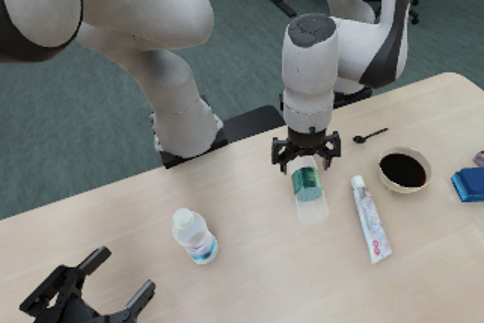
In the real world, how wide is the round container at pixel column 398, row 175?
11.8 cm
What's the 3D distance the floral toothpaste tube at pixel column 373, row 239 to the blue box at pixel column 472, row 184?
25.5 cm
